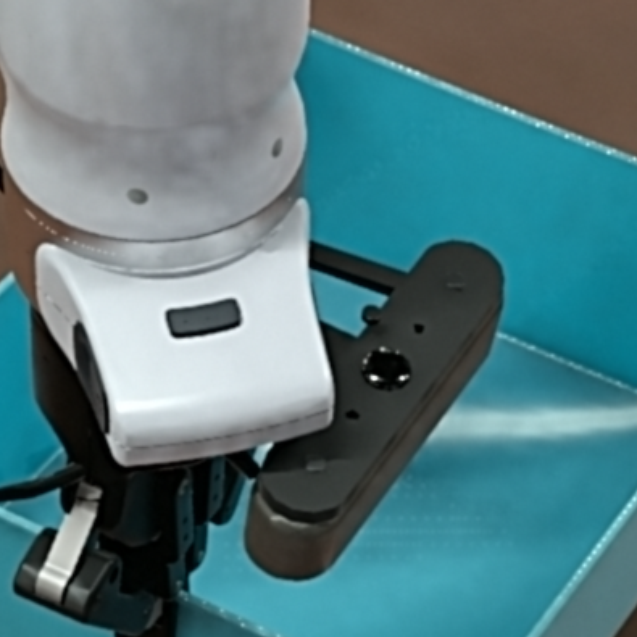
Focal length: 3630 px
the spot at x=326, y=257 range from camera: 1.09 m
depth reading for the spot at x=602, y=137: 1.61 m
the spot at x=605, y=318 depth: 1.45 m
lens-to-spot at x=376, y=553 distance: 1.36 m
